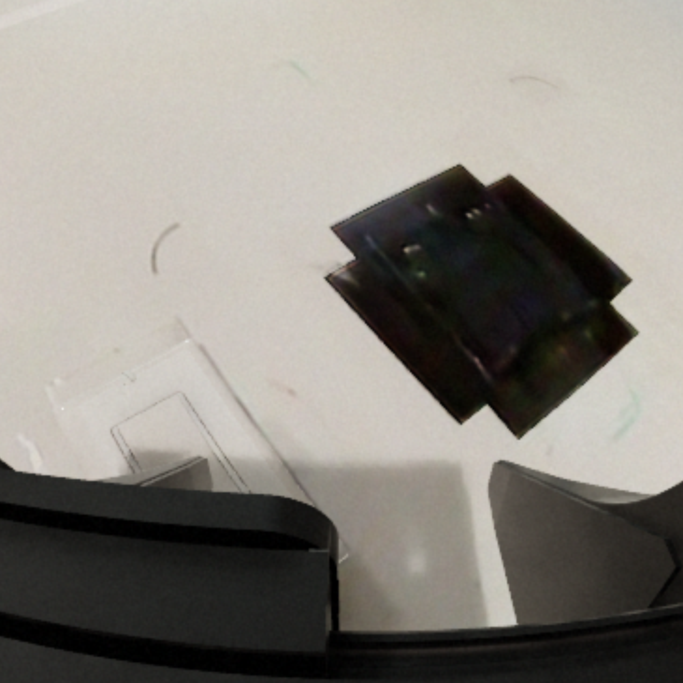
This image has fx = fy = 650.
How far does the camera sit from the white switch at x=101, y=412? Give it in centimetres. 24.1 cm
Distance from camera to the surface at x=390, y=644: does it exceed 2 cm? yes
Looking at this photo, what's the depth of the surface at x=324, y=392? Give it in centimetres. 28.8 cm
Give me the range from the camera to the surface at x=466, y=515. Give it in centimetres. 26.2 cm
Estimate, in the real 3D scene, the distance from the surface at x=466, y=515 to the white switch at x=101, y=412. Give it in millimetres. 153 mm
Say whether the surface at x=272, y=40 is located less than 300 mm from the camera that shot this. no
